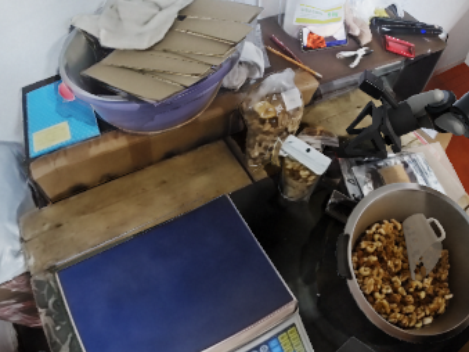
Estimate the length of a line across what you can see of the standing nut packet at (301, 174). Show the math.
Actual size ~ 9.5 cm
Edge pixels: (278, 160), (318, 184)
Size in pixels = sqrt((318 - 278)**2 + (184 - 160)**2) = 47 px
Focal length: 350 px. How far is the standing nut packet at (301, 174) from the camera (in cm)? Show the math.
Distance from the camera = focal length * actual size / size in pixels = 350 * 9.5 / 47 = 70.7 cm
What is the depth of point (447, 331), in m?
0.443
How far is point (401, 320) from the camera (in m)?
0.504
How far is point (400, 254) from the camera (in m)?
0.613
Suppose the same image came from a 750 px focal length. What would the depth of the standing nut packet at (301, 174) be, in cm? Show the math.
Distance from the camera = focal length * actual size / size in pixels = 750 * 9.5 / 47 = 151.6 cm
